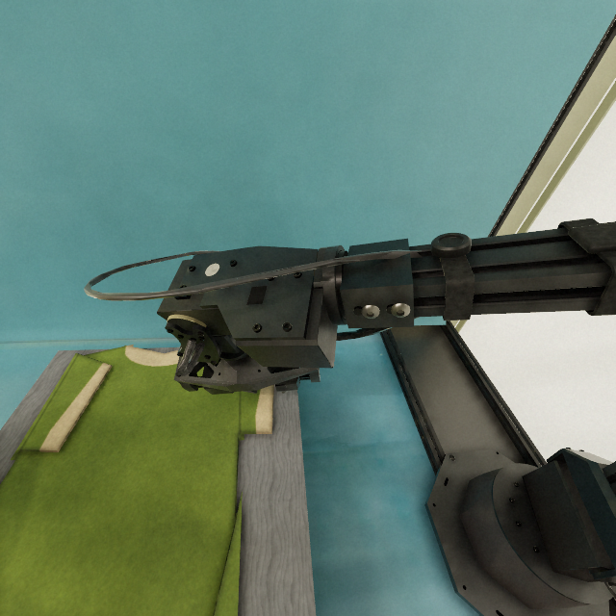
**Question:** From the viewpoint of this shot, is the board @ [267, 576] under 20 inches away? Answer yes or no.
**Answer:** Yes

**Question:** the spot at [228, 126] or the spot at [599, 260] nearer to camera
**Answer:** The spot at [599, 260]

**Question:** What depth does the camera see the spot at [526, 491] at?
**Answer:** 12.8 inches

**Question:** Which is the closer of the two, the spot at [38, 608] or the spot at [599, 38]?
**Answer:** The spot at [38, 608]

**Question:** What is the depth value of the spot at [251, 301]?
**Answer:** 5.7 inches

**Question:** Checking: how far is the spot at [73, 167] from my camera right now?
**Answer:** 14.7 inches

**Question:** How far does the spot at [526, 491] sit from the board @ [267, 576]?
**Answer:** 12.3 inches

